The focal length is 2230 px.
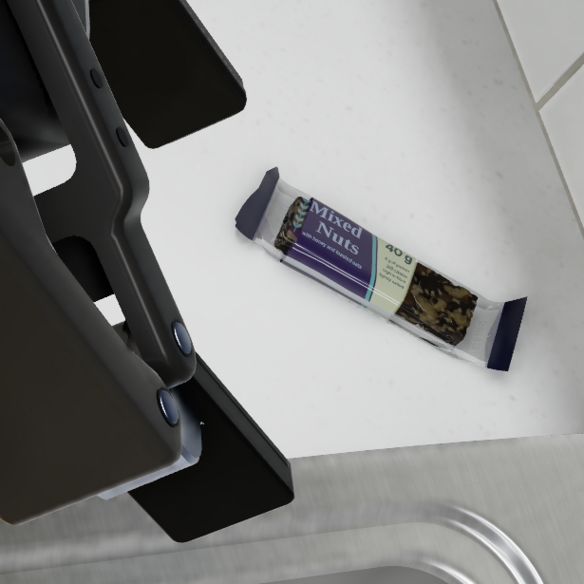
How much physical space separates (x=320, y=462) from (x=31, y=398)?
2.564 ft

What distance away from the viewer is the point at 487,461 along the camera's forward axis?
1110mm

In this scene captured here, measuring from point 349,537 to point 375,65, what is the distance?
0.938ft

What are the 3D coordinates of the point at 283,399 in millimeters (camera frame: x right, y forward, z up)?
(-4, 1080, -52)

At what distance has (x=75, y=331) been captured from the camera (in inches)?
11.14

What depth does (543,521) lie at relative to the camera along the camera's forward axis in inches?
43.59

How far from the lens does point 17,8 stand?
310 millimetres

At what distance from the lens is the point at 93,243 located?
12.34 inches

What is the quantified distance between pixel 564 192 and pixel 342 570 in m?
0.284

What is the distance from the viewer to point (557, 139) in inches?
48.57

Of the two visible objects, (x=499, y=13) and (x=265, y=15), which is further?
(x=499, y=13)

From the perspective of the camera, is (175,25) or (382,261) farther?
(382,261)

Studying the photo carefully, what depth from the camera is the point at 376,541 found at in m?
1.068

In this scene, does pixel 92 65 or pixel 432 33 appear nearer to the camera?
pixel 92 65

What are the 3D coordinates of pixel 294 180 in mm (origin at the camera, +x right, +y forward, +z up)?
(1, 1151, 57)

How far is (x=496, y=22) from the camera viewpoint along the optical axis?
127.3 cm

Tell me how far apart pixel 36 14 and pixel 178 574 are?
0.723 m
